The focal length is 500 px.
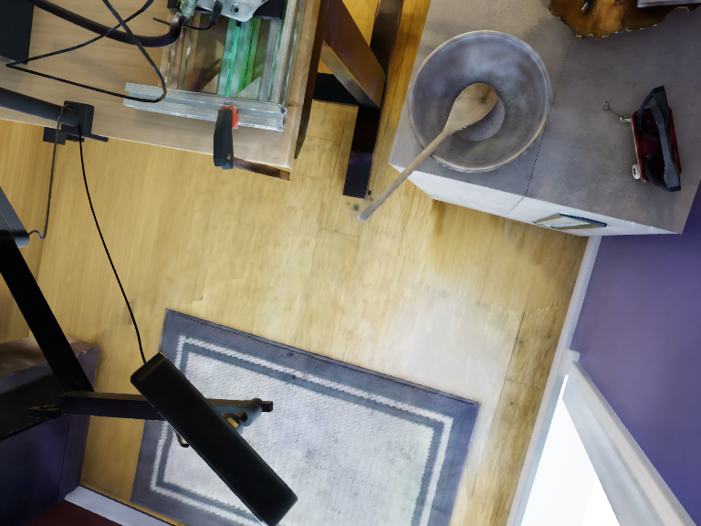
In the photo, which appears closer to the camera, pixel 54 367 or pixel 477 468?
pixel 54 367

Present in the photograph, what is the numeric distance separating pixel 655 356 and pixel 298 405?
1170 millimetres

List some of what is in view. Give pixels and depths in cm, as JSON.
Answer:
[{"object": "red toy wagon", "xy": [638, 171], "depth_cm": 70.4}, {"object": "wooden spoon", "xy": [469, 99], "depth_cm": 75.4}]

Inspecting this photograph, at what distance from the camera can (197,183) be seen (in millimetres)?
1750

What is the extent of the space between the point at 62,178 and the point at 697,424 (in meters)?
2.061

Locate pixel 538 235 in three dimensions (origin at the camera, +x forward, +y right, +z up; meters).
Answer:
(1.471, 0.558, 0.082)

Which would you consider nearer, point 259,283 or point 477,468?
point 477,468

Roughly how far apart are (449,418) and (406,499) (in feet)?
1.011

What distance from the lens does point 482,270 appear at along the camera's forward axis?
1.518 meters

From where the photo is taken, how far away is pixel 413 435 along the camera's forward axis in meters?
1.593

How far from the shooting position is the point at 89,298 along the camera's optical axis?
1892mm

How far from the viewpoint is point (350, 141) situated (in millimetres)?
1601

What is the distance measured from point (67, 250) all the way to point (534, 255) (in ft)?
5.548

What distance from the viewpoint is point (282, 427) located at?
5.604 feet

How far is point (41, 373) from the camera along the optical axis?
1.642 metres

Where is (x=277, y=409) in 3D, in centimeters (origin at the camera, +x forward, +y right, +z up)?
(171.0, -25.3, -50.4)

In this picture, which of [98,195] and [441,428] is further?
[98,195]

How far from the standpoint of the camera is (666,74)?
27.85 inches
